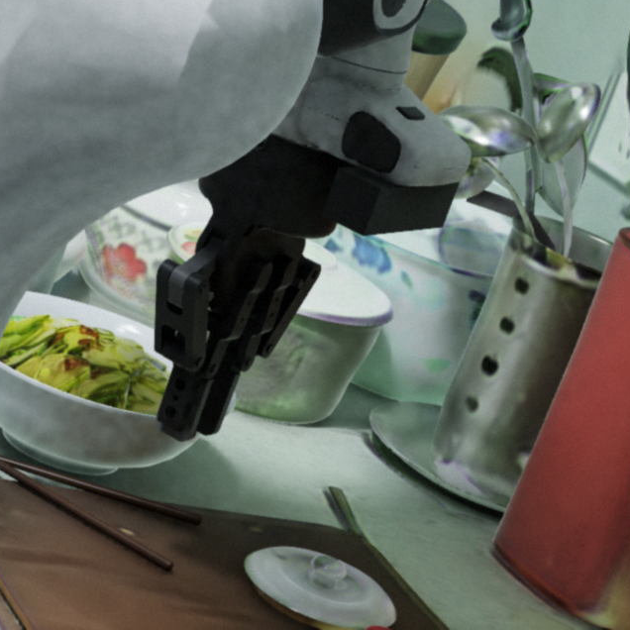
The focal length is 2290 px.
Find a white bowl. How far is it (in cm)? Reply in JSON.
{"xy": [47, 432], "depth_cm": 126.7}
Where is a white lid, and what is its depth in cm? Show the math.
Position in the image: (284, 580)
Edge pixels: (244, 560), (395, 620)
Size in pixels = sqrt((395 - 244)^2 + (620 - 560)^2) = 162 px
True size ≈ 8.8 cm
Depth = focal length * true size / size in pixels = 2290 * 8.8 / 162 = 124.4 cm
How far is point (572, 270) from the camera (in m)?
1.49
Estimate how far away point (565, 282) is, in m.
1.49
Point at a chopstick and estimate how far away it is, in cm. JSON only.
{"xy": [132, 543], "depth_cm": 122.0}
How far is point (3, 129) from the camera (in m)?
0.71
